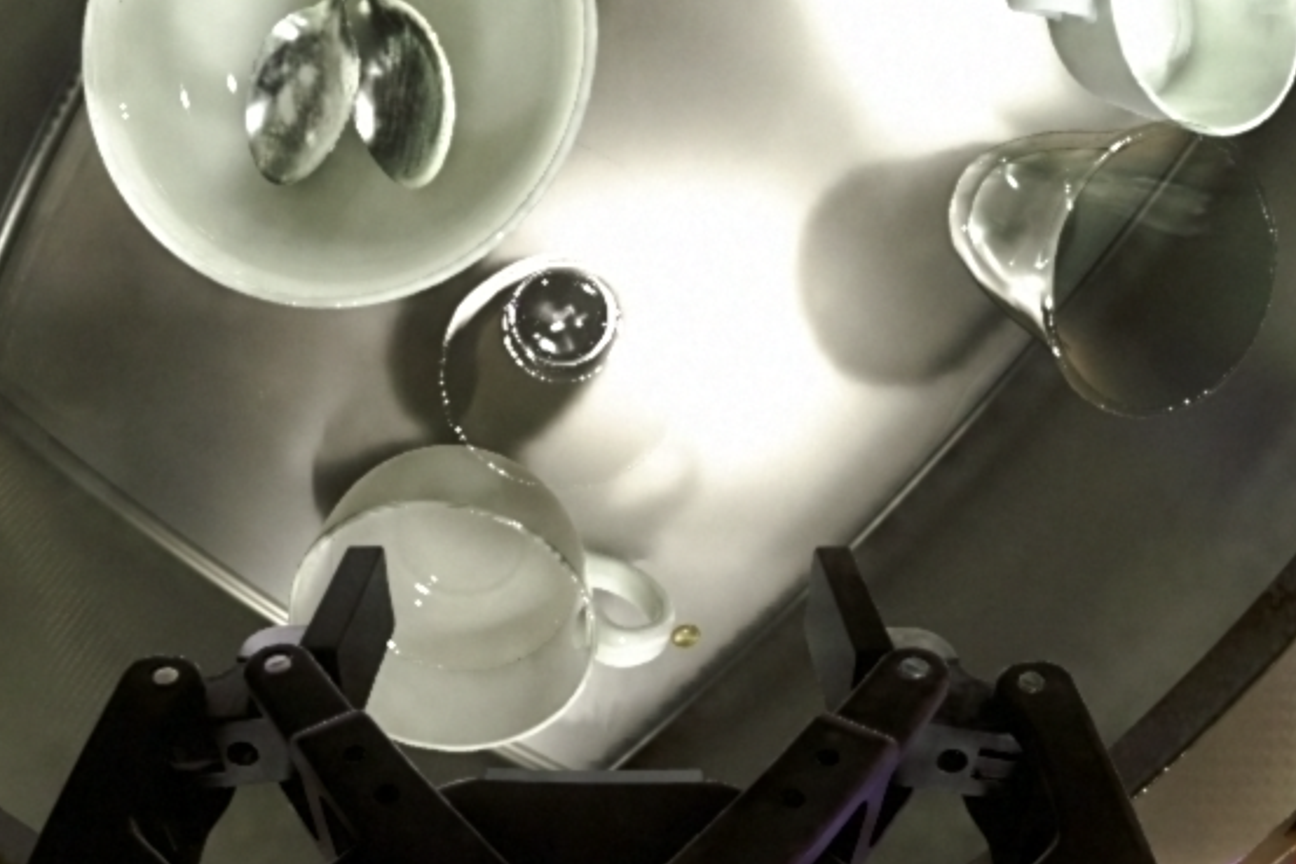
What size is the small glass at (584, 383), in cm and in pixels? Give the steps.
Real size ≈ 7.5 cm
Edges: (454, 318), (670, 426)
Size in pixels = √((670 - 454)² + (426 - 318)²) = 241 px
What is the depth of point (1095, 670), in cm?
23.3
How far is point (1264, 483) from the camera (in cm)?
21.5
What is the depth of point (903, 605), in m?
0.329
